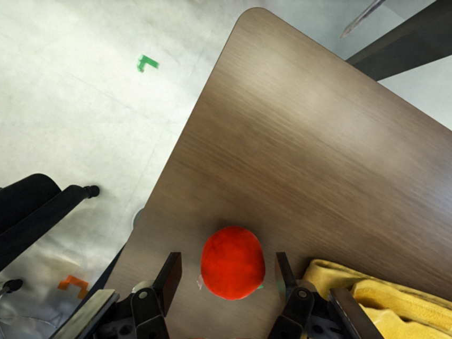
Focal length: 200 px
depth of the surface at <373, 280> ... 17.5 cm
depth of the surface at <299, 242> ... 18.0 cm
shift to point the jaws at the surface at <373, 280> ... right 12.7 cm, then down 3.0 cm
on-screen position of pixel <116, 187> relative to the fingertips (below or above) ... above
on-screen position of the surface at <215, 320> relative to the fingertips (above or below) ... below
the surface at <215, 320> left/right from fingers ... left 1.5 cm
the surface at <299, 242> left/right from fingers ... right 6.4 cm
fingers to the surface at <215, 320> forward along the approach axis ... 1.8 cm
